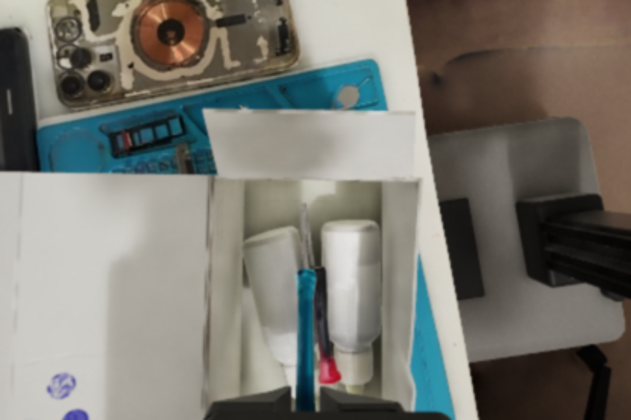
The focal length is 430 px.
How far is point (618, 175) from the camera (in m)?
1.075
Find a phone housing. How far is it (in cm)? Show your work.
Position in the image: (187, 3)
Edge pixels: (51, 53), (291, 8)
Span in pixels = √((291 − 51)² + (53 − 8)²) = 244 px
Physical span ≈ 16.0 cm
Distance = focal length × physical span / span in pixels = 430 × 16.0 / 244 = 28.2 cm
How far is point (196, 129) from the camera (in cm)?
28.3
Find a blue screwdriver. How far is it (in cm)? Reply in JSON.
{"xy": [307, 396], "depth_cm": 18.5}
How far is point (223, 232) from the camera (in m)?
0.211
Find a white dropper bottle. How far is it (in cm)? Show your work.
Position in the image: (354, 331)
Edge pixels: (350, 219), (354, 384)
Span in pixels = √((354 − 350)² + (384 − 219)²) = 165 px
Physical span ≈ 9.4 cm
Distance = focal length × physical span / span in pixels = 430 × 9.4 / 165 = 24.5 cm
